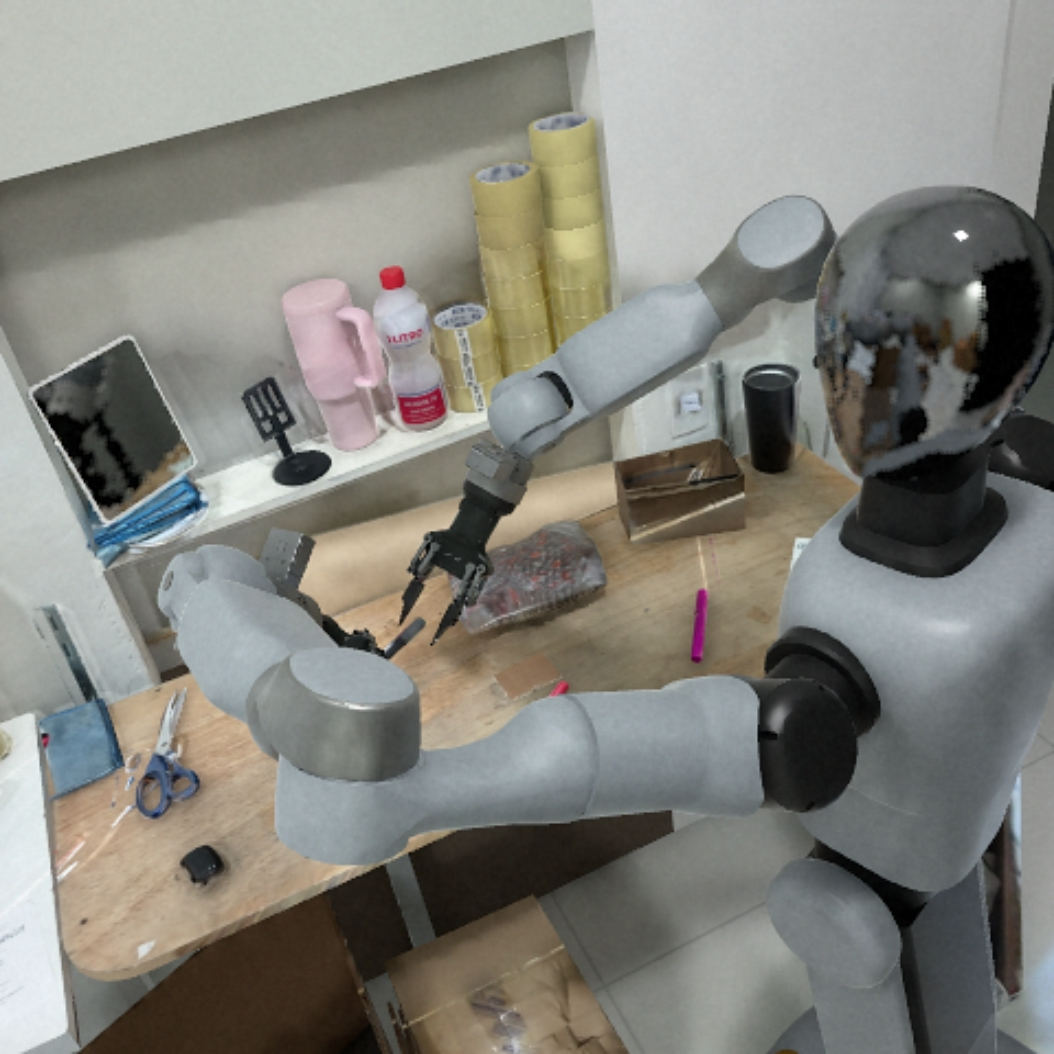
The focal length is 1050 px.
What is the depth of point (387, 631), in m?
1.540
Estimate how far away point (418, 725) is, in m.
0.656
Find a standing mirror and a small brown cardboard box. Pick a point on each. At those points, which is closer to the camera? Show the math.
Standing mirror: pixel (108, 431), depth ≈ 139.7 cm
Small brown cardboard box: pixel (657, 481), depth ≈ 166.2 cm
Compare the depths: 139.7 < 166.2
Answer: standing mirror
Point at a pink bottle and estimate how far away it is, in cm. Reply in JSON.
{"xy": [343, 394], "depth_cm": 149.5}
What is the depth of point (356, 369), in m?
1.489
